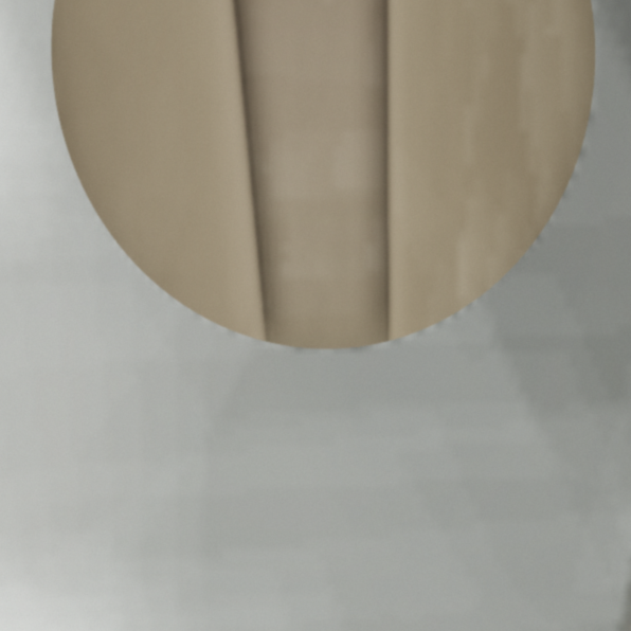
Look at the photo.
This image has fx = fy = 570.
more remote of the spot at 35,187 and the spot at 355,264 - the spot at 355,264
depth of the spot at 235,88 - 108 mm
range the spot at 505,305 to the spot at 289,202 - 111 mm
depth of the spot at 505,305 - 17 mm
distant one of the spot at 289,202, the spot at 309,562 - the spot at 289,202
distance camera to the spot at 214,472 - 20 mm
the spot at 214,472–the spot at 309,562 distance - 5 mm
